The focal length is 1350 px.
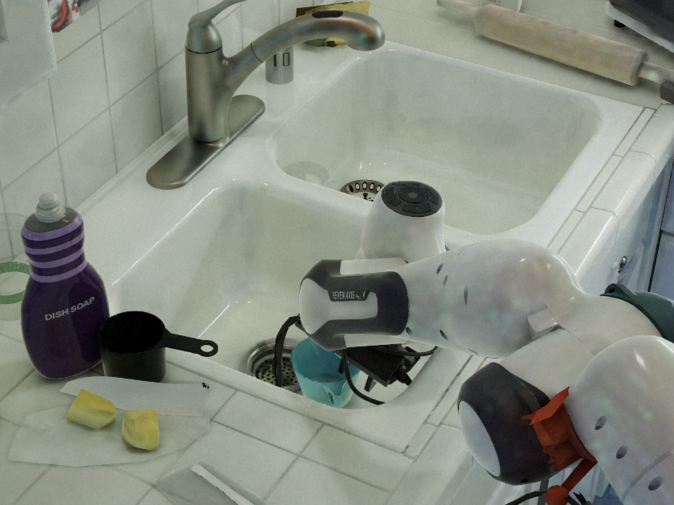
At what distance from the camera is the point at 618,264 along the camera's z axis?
6.244 feet

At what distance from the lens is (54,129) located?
168.5 centimetres

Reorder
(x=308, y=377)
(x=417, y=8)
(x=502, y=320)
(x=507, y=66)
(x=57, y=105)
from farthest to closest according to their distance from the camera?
(x=417, y=8) → (x=507, y=66) → (x=308, y=377) → (x=57, y=105) → (x=502, y=320)

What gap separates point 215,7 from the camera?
1790mm

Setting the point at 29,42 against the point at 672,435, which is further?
the point at 29,42

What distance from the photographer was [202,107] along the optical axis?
1.860 m

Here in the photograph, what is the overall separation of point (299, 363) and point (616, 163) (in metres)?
0.527

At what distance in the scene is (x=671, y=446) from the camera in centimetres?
95.3

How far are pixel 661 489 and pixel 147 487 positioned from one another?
0.625 m

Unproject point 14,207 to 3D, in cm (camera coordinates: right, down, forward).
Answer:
(-39.9, -5.6, 165.8)

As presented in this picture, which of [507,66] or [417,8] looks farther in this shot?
[417,8]

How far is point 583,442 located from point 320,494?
1.397 feet

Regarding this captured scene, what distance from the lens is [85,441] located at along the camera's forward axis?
4.754 ft

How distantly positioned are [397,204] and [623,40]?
2.803ft

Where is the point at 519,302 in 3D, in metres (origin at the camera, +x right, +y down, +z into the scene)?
(0.154, 0.042, 1.135)

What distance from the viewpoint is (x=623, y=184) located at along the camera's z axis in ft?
6.064

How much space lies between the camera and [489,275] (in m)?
1.150
